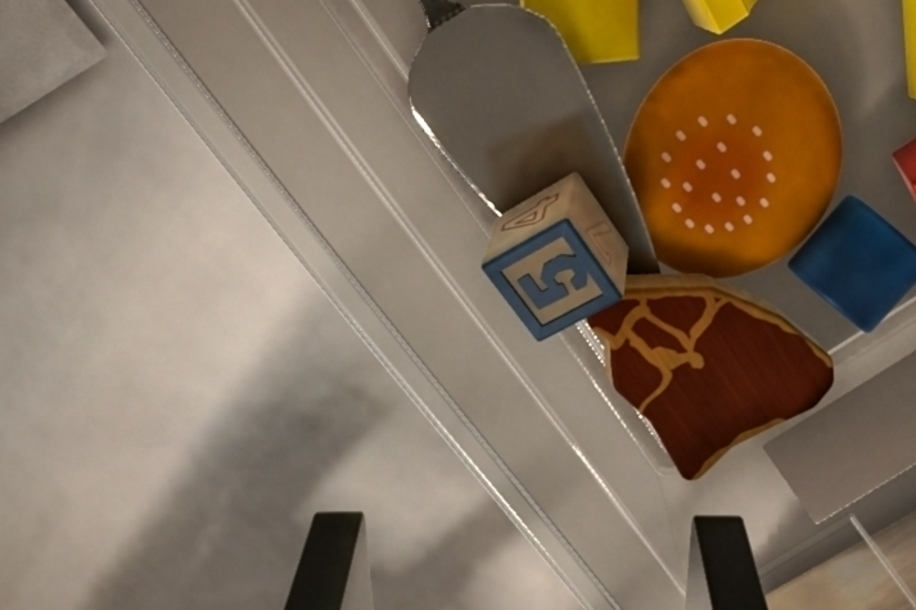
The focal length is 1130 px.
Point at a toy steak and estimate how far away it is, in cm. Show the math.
Pixel: (700, 342)
Opposite edges: (633, 407), (770, 303)
Size in the image = sqrt((770 - 633)^2 + (407 - 303)^2) = 172 px
Physical size: about 5.3 cm
Depth = focal length * physical size / size in the image = 1130 * 5.3 / 172 = 34.8 cm
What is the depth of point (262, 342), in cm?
35.8
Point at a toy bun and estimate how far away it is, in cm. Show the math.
Pixel: (748, 200)
Opposite edges: (697, 48), (774, 261)
Size in the image = sqrt((774 - 697)^2 + (261 - 48)^2) = 226 px
Physical size: about 6.8 cm
Depth = focal length * physical size / size in the image = 1130 * 6.8 / 226 = 34.0 cm
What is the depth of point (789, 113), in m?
0.327
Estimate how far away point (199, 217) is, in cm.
33.9
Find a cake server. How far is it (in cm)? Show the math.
Pixel: (466, 81)
Opposite edges: (457, 173), (596, 104)
Size in the image = sqrt((596 - 457)^2 + (173 - 104)^2) = 155 px
Physical size: about 4.6 cm
Depth = focal length * physical size / size in the image = 1130 * 4.6 / 155 = 33.5 cm
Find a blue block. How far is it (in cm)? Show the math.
Pixel: (842, 266)
Opposite edges: (817, 227), (901, 300)
Size in the image = sqrt((901 - 817)^2 + (300 - 227)^2) = 111 px
Physical size: about 3.5 cm
Depth = focal length * physical size / size in the image = 1130 * 3.5 / 111 = 35.6 cm
